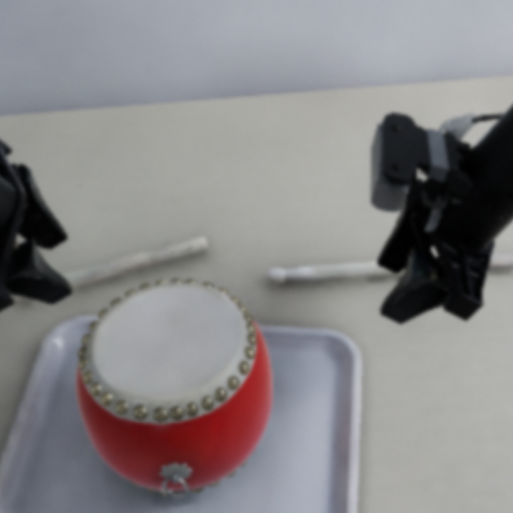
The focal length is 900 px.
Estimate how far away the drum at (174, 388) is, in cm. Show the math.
True size ≈ 15.0 cm
Opposite edges: (174, 279), (174, 496)
Size in pixels = 496 - 279 = 217 px
Depth = focal length * true size / size in pixels = 900 * 15.0 / 217 = 62.2 cm
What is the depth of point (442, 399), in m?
0.713
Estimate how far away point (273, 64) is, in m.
0.985
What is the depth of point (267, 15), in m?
0.942
